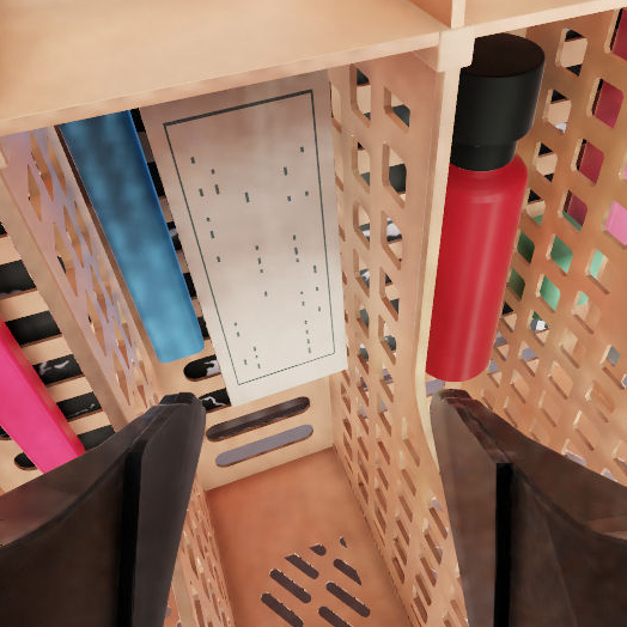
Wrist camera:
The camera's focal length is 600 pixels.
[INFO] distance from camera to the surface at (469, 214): 8.3 inches
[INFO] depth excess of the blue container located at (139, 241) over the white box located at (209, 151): 1.6 inches
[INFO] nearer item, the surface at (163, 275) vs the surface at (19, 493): the surface at (19, 493)
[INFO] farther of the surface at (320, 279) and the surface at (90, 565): the surface at (320, 279)
